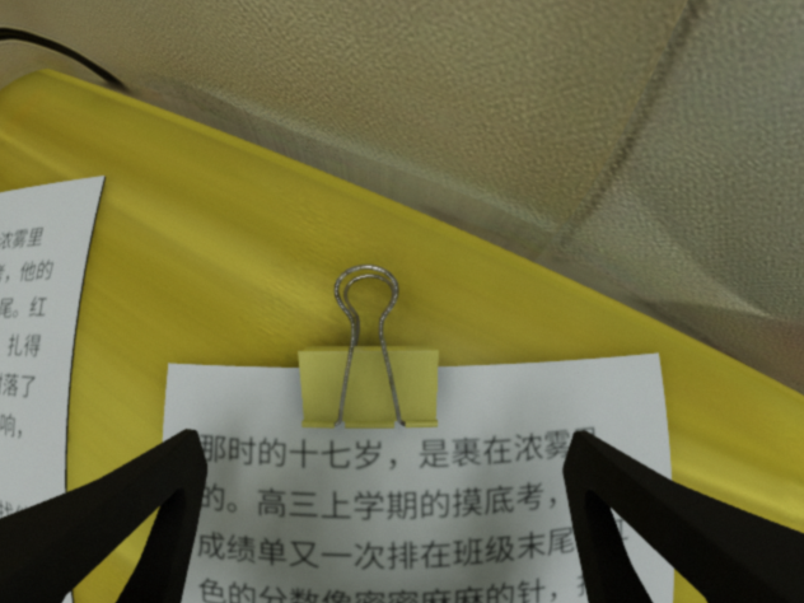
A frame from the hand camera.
> How far away from the viewer does the yellow binder clip located at column 344, row 375 sit?
16.0 centimetres
> Sideways move to line up with the yellow binder clip located at column 344, row 375, please.
left: 1.4 centimetres
> Along the gripper's pointing direction, how far is the fingertip plane from the spot at column 368, row 1?
6.4 centimetres
> Distance and direction, both horizontal and vertical, from the gripper's aim to the spot at column 640, row 230?
right: 9.3 centimetres and up: 3.5 centimetres
> Along the direction of approach, how far does the spot at column 69, row 249 lie ahead of the tips?
10.5 centimetres
> What left/right and up/down correction puts the spot at column 368, row 1 dead ahead of the jaws?
left: 0.5 centimetres and up: 10.7 centimetres
> From the fingertips, how far forward (along the gripper axis) is the spot at column 640, row 230?
6.8 centimetres
> Which way to the spot at column 69, row 249 from the tool tip, left or right?
left
